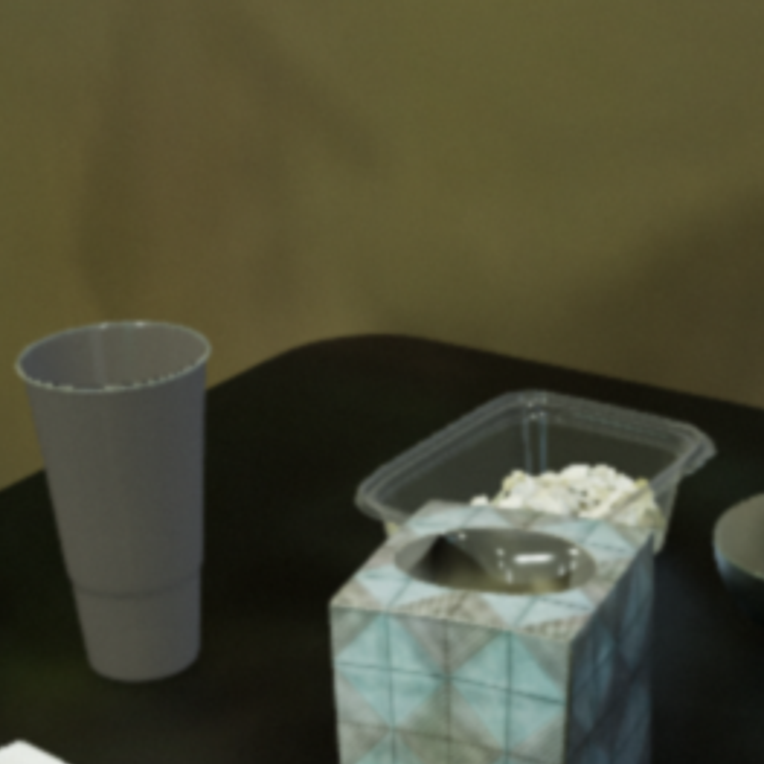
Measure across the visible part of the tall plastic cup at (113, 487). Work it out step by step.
True size ~ 18.7 cm
Edges: (113, 319), (113, 679)
Apparent size = 679 - 319 = 360 px
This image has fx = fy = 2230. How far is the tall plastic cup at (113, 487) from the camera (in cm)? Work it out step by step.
Depth = focal length * true size / apparent size = 2230 * 18.7 / 360 = 115.8 cm
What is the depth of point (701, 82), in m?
1.435
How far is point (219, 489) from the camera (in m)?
1.393
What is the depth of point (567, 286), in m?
1.550
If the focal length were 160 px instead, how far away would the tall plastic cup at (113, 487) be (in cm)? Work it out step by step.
Depth = focal length * true size / apparent size = 160 * 18.7 / 360 = 8.3 cm
